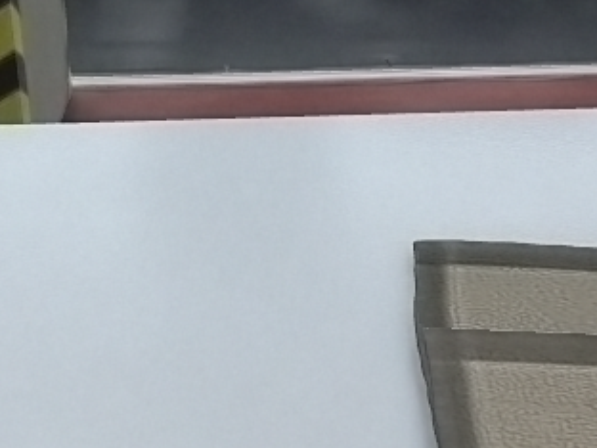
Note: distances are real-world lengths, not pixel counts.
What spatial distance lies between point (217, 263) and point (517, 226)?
0.385 ft

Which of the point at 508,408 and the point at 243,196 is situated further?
the point at 243,196

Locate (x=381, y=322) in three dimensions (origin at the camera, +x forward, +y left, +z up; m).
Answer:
(0.322, -0.026, -0.032)

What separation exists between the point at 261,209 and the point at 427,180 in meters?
0.07

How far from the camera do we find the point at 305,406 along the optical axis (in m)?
0.28

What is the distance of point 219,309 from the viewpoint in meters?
0.33

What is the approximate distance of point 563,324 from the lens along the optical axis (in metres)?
0.32

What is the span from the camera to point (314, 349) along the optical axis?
1.011 ft

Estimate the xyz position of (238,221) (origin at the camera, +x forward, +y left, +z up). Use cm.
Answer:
(38.1, 2.4, 0.1)

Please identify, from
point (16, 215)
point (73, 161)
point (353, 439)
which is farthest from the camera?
point (73, 161)

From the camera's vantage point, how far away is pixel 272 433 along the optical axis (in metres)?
0.27

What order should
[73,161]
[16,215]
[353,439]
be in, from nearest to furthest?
[353,439], [16,215], [73,161]

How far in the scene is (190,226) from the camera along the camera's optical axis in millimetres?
376

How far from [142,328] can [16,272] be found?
0.06 meters

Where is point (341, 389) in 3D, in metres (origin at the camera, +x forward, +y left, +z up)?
(0.291, -0.012, -0.048)

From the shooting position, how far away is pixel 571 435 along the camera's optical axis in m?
0.27

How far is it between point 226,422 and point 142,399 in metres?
0.03

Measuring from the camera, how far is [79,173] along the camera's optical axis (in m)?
0.42

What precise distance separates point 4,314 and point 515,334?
16.4 centimetres

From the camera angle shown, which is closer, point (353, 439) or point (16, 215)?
point (353, 439)

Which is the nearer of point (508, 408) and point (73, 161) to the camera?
point (508, 408)

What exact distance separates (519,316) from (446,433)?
67 mm

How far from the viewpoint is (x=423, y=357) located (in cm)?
30.0
